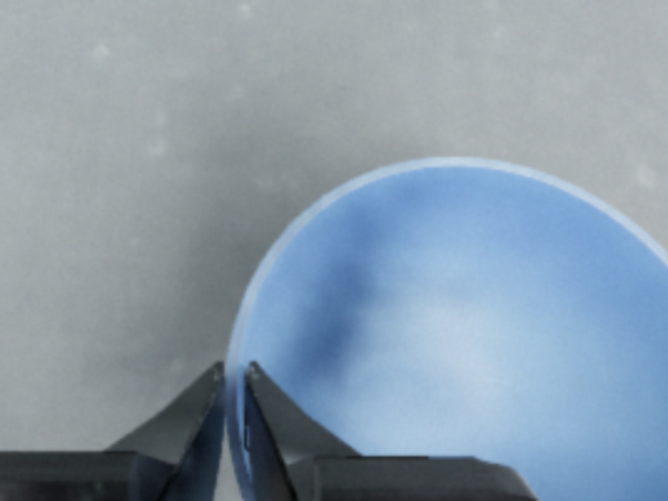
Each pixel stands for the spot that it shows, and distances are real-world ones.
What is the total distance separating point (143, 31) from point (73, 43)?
0.149 ft

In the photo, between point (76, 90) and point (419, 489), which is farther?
point (76, 90)

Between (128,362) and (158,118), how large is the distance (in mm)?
153

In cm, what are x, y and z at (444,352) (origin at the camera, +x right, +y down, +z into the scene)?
(4.3, 4.5, 20.7)

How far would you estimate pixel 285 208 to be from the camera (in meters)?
0.283

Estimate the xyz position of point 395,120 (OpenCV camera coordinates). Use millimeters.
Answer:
(32, -81, 329)

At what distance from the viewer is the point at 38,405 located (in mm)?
201

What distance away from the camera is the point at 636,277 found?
0.172 m

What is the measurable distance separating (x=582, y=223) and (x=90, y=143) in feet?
0.818

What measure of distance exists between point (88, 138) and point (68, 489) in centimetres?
26.7

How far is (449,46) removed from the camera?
0.366 metres

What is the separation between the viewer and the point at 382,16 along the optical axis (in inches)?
14.19

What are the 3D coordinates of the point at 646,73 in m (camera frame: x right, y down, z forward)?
(0.208, -0.119, 0.403)

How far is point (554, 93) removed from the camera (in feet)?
1.225

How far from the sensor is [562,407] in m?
0.191

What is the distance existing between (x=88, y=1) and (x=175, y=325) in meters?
0.228

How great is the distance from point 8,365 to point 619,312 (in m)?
0.266

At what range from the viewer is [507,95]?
1.186 ft

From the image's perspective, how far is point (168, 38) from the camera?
1.004ft
